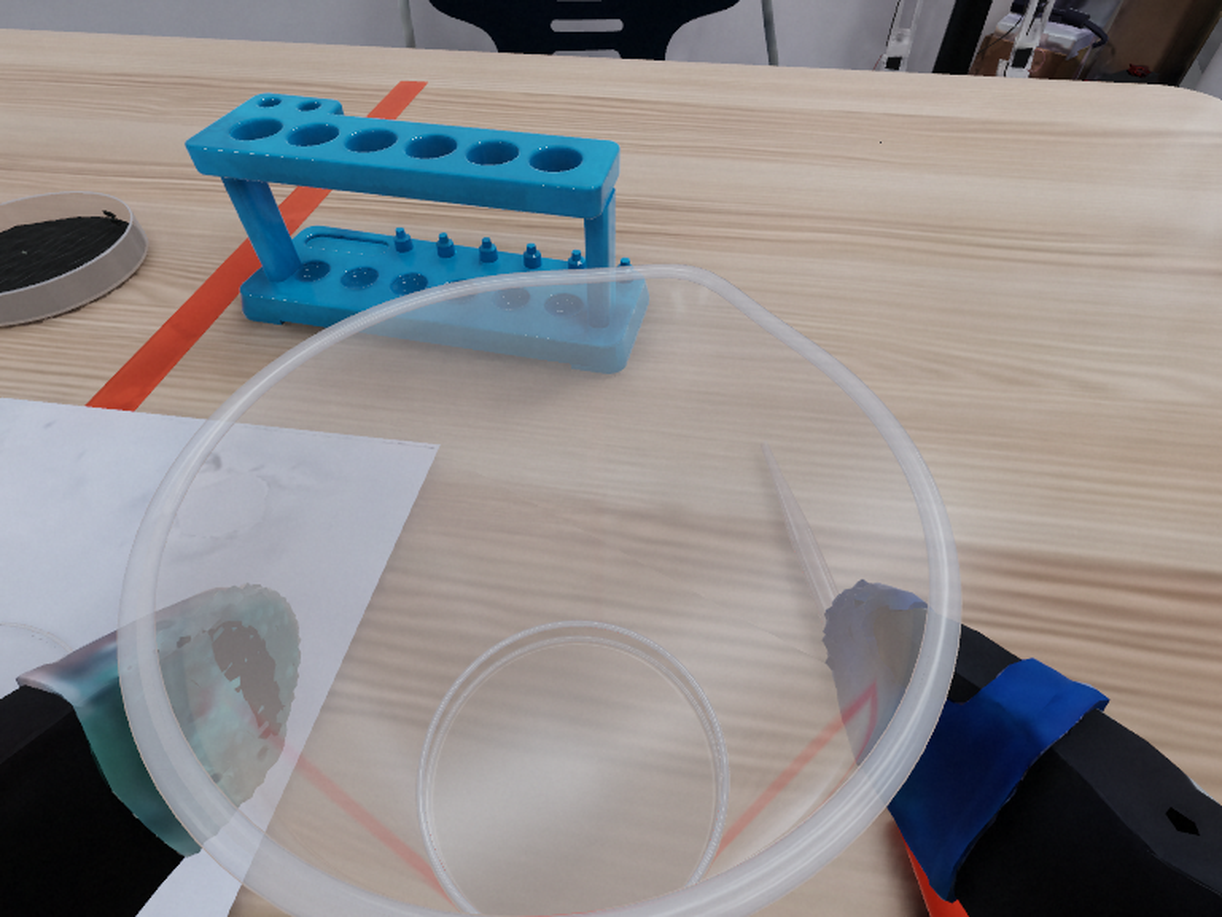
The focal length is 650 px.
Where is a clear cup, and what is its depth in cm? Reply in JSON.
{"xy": [527, 494], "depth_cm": 11.8}
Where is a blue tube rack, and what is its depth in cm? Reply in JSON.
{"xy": [263, 140], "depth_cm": 22.3}
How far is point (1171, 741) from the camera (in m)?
0.160
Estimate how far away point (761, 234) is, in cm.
31.4
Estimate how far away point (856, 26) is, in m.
1.529
